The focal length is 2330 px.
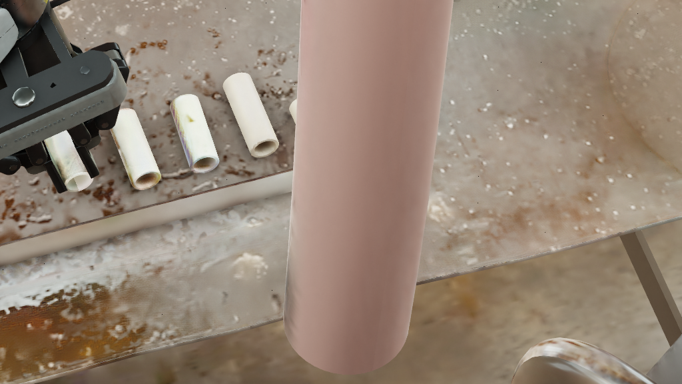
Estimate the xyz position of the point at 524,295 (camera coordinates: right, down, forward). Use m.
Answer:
(0.202, 0.113, 2.562)

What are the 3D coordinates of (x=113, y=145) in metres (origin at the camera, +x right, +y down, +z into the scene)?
(-0.167, -0.034, 1.717)

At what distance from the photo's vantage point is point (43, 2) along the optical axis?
1.489 metres

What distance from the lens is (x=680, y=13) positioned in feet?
5.935

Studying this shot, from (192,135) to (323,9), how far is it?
411 mm

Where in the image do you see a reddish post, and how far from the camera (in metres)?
(342, 291), 1.529 metres

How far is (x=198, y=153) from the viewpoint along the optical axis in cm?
169.0

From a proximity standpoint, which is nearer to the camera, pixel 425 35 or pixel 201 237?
pixel 425 35

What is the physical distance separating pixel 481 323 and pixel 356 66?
123.9 centimetres

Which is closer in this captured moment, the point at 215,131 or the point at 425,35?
the point at 425,35

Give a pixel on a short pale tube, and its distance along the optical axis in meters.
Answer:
[241,97], 1.720 meters

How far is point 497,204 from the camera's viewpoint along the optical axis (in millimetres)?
1702

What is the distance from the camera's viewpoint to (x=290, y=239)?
5.058 feet

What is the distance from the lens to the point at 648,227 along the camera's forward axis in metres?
1.699

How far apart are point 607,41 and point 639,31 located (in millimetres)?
28

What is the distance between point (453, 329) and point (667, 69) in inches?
31.65

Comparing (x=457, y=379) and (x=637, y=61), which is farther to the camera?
(x=457, y=379)

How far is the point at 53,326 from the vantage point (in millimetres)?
1629

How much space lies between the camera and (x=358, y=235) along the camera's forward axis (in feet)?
4.825
